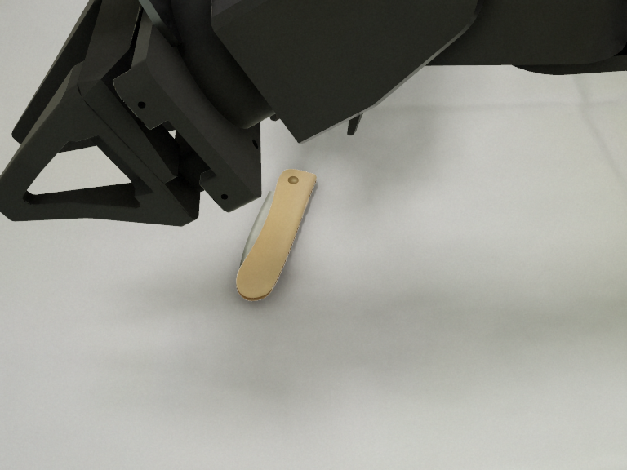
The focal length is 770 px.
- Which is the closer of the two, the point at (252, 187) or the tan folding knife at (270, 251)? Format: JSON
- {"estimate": "point at (252, 187)"}
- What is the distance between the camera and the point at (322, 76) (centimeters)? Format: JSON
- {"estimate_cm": 25.2}
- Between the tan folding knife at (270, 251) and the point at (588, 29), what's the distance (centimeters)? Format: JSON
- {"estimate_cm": 23.2}
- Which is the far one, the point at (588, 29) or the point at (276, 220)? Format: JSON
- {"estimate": "point at (276, 220)"}
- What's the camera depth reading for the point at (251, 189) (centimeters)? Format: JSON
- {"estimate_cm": 26.7}
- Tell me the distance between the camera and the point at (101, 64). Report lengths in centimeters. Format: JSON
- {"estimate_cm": 25.3}
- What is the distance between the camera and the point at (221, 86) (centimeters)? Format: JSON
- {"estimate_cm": 26.3}
